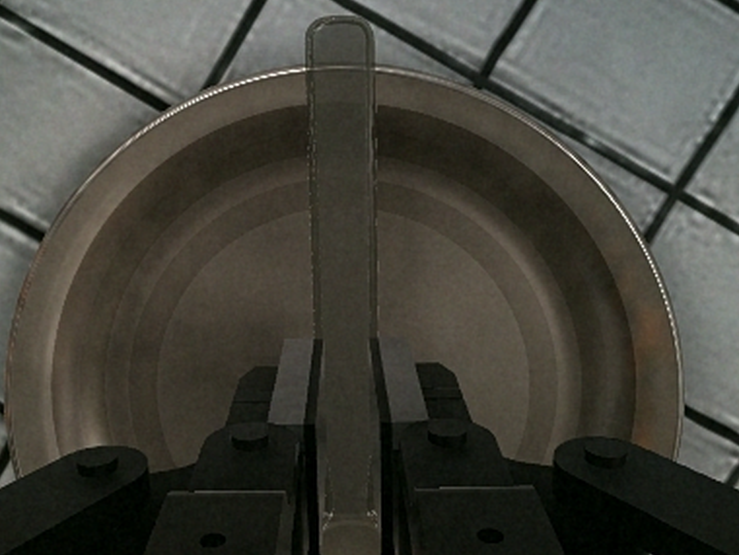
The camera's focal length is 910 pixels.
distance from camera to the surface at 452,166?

190 millimetres

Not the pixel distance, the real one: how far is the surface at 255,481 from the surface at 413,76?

96 millimetres

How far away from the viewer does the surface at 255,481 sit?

105 millimetres

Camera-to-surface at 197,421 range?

200 millimetres

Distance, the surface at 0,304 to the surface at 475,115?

109 millimetres

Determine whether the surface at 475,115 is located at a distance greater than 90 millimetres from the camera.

Yes

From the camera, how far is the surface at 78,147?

188 millimetres

